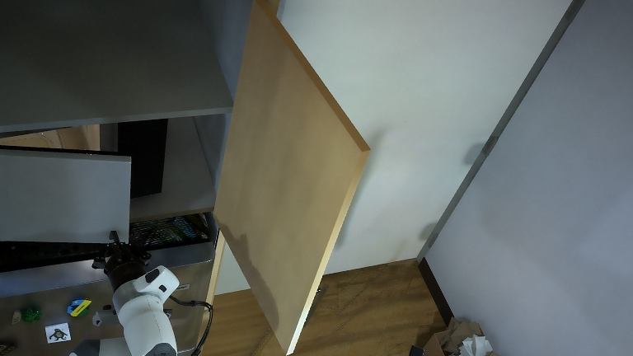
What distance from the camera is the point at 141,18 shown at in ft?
5.21

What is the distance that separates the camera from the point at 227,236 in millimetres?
1647

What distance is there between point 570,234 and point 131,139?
1.94 m

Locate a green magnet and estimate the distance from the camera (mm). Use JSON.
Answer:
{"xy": [25, 316], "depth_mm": 1569}

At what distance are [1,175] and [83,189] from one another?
0.505ft

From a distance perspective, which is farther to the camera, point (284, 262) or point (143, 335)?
point (284, 262)

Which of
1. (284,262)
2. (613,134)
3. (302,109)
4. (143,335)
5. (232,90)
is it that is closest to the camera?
(302,109)

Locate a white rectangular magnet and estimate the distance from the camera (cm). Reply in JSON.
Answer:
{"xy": [52, 335], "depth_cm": 169.3}

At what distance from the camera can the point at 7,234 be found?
1466mm

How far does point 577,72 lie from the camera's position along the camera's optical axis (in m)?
2.62

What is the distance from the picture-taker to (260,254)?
149.1 cm

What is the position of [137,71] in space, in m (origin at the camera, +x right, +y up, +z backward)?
(-0.387, 0.230, -1.474)

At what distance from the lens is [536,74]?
2.85 meters

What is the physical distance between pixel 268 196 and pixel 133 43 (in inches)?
19.08

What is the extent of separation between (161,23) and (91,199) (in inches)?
17.94

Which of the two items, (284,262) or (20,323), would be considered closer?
(284,262)

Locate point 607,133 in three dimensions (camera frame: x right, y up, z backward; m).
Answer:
(1.074, 0.162, -2.518)

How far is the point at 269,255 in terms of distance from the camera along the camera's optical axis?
144.8cm

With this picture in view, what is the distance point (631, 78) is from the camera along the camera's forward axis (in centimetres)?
238.9

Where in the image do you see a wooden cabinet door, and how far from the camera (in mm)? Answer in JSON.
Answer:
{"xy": [282, 171], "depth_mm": 1289}
